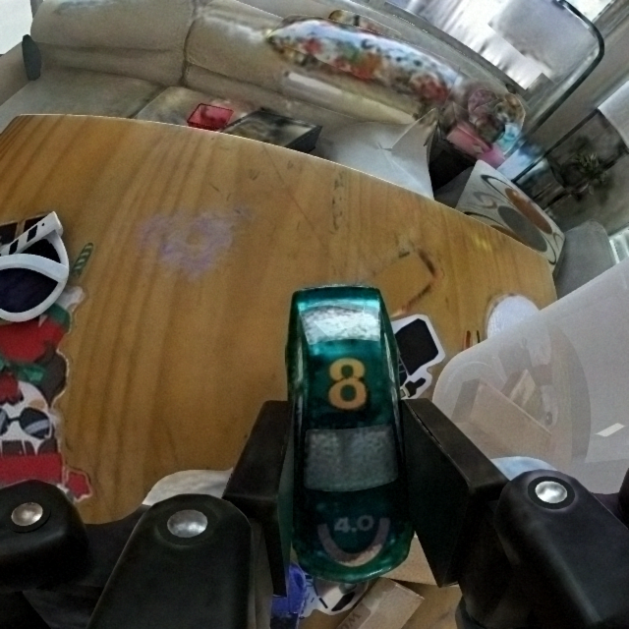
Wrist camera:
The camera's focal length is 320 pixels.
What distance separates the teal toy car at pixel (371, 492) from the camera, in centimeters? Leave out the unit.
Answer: 5.6
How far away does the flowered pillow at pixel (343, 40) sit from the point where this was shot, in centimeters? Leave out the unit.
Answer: 78.7
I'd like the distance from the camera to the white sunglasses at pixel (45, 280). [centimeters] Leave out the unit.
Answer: 11.8
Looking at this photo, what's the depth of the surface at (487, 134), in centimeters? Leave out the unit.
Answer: 104.7
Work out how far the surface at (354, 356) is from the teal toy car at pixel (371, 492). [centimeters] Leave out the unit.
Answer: 2.8
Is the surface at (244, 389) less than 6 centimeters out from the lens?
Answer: No.
